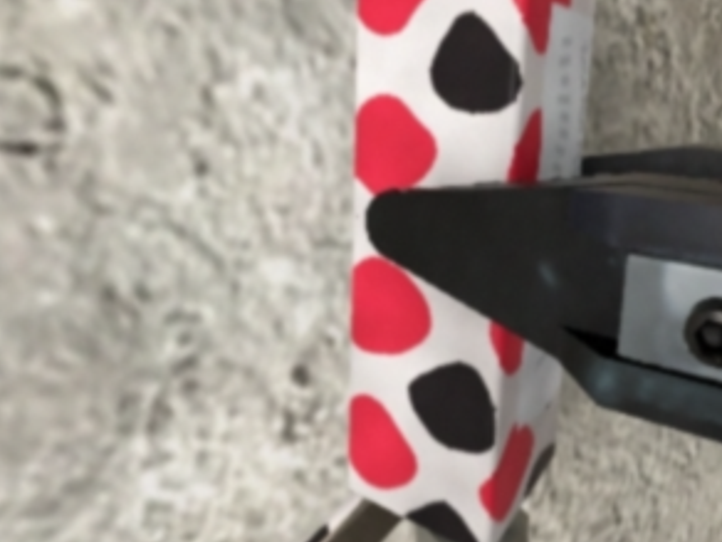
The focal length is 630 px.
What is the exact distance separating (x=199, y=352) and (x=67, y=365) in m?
0.022

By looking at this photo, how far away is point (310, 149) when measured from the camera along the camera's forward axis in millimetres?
126

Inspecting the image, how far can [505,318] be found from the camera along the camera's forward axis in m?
0.068

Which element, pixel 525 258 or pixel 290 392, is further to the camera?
pixel 290 392

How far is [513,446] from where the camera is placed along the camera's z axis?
8.6 cm

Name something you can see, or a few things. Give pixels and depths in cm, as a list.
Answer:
- small red dotted carton [426, 426]: 8.6 cm

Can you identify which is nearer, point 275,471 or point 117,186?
point 117,186

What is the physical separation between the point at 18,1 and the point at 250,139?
0.042 metres

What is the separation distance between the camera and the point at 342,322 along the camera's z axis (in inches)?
5.59

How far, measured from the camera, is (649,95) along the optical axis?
0.170 m

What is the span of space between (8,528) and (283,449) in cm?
4.9

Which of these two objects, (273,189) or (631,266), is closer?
(631,266)

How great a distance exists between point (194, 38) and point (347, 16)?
3.0cm

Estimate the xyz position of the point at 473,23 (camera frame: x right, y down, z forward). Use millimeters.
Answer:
(13, -28, 66)

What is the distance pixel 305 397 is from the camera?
14.3 centimetres

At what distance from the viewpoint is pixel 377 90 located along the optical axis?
0.251ft

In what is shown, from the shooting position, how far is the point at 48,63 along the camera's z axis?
0.101 meters

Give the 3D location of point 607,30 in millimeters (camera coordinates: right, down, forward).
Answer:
(67, -65, 155)
